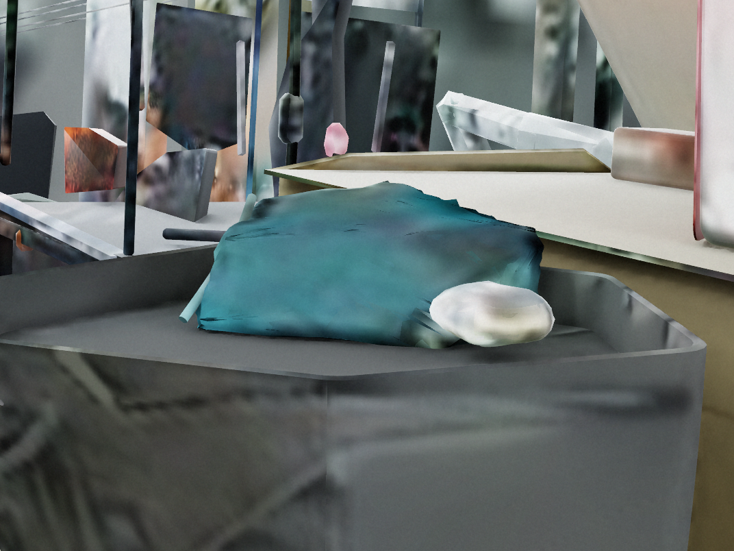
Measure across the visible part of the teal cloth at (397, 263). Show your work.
True size ≈ 19.3 cm
Edges: (215, 249), (540, 275)
Size in pixels = sqrt((540 - 215)^2 + (275 - 249)^2) = 326 px
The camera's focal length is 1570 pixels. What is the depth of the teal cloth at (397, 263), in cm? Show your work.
Distance = focal length * true size / size in pixels = 1570 * 19.3 / 326 = 92.9 cm
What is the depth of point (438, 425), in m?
0.711
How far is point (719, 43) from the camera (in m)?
1.003
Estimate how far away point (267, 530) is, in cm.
71.5
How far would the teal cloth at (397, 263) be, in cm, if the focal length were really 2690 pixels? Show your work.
Distance = focal length * true size / size in pixels = 2690 * 19.3 / 326 = 159.3 cm
